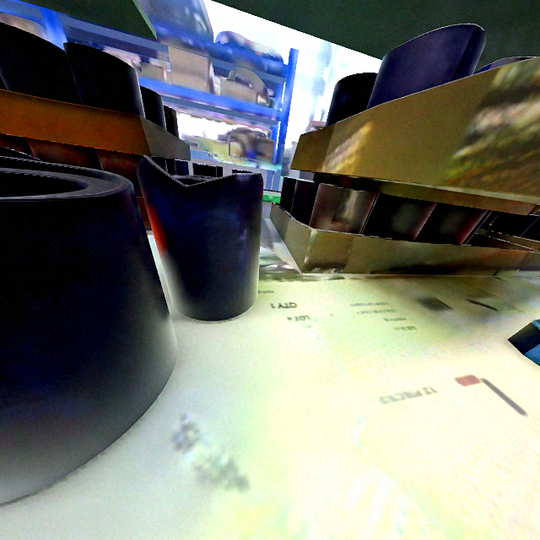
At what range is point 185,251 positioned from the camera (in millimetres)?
115

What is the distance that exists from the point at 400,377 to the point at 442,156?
0.610 ft

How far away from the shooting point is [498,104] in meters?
0.109

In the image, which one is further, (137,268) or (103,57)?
(103,57)

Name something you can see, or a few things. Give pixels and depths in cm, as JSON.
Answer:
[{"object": "brown box", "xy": [449, 126], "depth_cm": 13.0}, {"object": "stacked tray", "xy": [87, 122], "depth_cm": 25.2}, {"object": "cardboard tray", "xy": [495, 260], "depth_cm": 32.9}, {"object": "dark hollow cylinder", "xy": [219, 224], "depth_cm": 10.8}]

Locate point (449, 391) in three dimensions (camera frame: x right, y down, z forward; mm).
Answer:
(140, 94, 128)

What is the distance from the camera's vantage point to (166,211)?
4.12 inches

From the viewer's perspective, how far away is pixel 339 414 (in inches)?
4.14

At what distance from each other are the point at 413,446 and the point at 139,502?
143 mm

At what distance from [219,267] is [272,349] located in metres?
0.080

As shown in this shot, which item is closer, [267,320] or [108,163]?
[267,320]

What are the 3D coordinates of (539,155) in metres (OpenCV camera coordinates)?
(0.167, -0.071, 0.102)

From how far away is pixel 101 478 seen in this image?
2.88 inches

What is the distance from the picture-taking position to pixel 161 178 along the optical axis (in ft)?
0.312

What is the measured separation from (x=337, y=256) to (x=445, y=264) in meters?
0.233

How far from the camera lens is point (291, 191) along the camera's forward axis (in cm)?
41.7

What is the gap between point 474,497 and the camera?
0.083m

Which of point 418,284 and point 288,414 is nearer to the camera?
point 288,414
